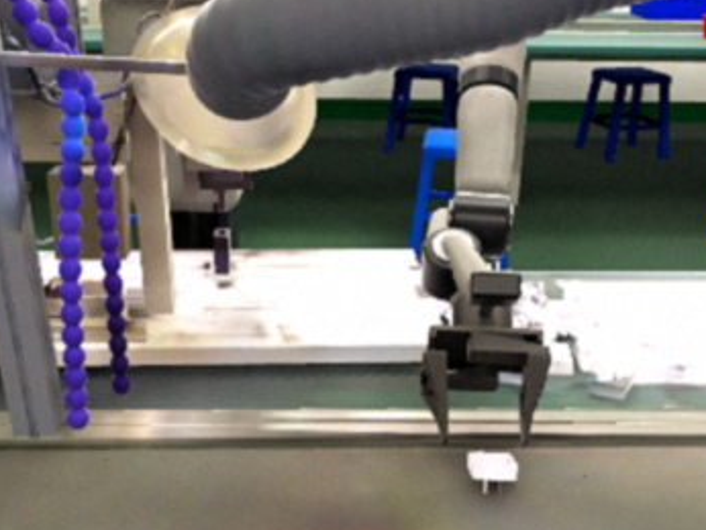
(1) i need the depth for point x=660, y=459
Solution: Around 85.6 cm
(2) Now find how far point x=680, y=312 is from point x=372, y=431.
Solution: Around 49.8 cm
(3) Is point x=372, y=431 more distant from the camera than 57 cm?
Solution: Yes
(4) I'd like the distance from the camera to point x=680, y=312.
Solution: Around 117.3 cm
(5) camera to point x=600, y=526 distance pls
Solution: Around 75.5 cm
(6) What's the distance from my viewpoint to point x=113, y=427?
Solution: Around 87.5 cm
(7) Checking: how far is point x=205, y=365 from point x=513, y=410?
Solution: Around 33.3 cm
(8) At what distance from the camera does point x=513, y=410 appear?
Solution: Around 92.3 cm
